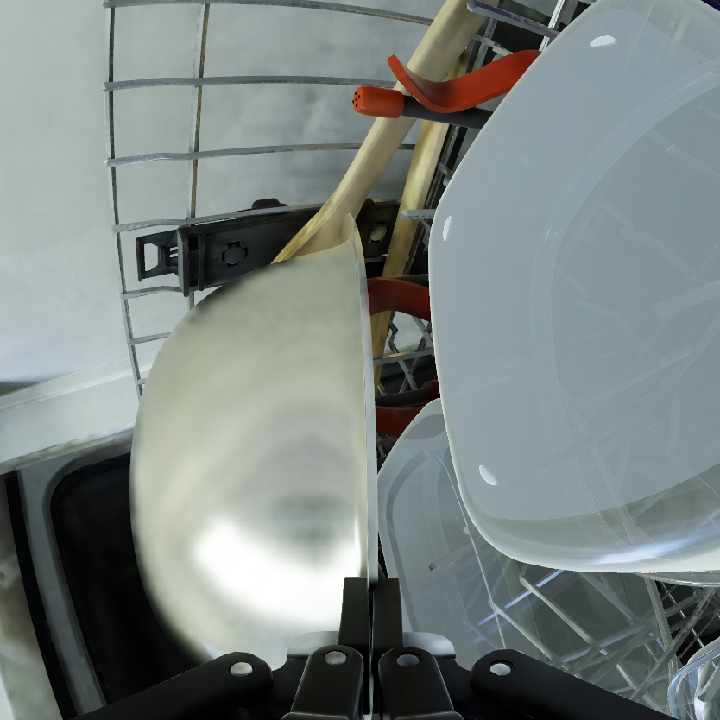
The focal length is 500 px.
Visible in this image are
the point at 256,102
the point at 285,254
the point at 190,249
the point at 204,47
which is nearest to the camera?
the point at 204,47

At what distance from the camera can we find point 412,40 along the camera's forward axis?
371 millimetres

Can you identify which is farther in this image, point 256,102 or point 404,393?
point 256,102

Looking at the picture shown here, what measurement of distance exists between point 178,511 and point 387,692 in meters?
0.10

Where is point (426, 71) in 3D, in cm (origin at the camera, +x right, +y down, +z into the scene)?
(3.2, -14.5, 22.2)

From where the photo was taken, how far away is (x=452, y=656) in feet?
0.32

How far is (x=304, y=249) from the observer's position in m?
0.29

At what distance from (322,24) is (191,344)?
0.29 metres

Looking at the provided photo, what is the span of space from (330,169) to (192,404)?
337 millimetres

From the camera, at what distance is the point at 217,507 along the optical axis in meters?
0.15

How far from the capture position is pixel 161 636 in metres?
0.79

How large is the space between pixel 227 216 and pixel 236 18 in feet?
0.54

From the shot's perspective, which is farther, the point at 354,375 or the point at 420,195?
the point at 420,195

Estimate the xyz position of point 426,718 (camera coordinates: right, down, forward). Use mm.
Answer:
(11, 58, 67)

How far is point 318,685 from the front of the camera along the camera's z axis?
0.265 feet

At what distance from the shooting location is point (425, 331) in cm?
31.0

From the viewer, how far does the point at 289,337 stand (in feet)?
0.56

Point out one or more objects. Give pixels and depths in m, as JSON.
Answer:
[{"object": "translucent plastic container", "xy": [626, 242], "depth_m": 0.093}]
